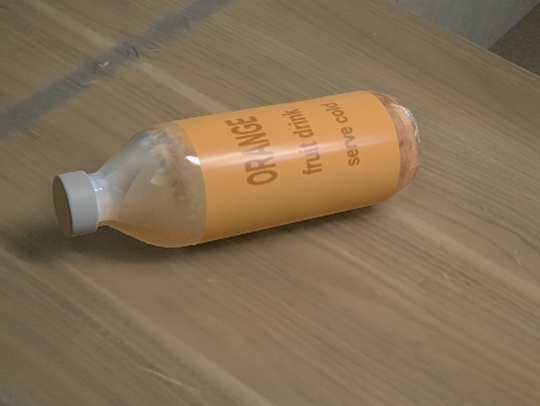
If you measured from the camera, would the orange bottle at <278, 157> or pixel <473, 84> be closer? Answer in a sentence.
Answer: Between the orange bottle at <278, 157> and pixel <473, 84>, the one closer to the camera is the orange bottle at <278, 157>.
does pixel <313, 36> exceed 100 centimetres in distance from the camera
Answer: no
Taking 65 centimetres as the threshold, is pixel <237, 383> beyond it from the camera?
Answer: no
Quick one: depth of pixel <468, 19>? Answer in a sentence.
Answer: From the look of it, pixel <468, 19> is 221.2 centimetres from the camera.
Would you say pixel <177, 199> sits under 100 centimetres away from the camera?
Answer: yes
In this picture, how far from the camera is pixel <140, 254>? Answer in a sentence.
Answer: The camera is separated from pixel <140, 254> by 56.6 centimetres.
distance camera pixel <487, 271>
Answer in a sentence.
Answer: The depth of pixel <487, 271> is 60.0 centimetres.
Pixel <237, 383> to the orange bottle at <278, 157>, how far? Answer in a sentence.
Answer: The vector from pixel <237, 383> to the orange bottle at <278, 157> has a length of 12.3 centimetres.
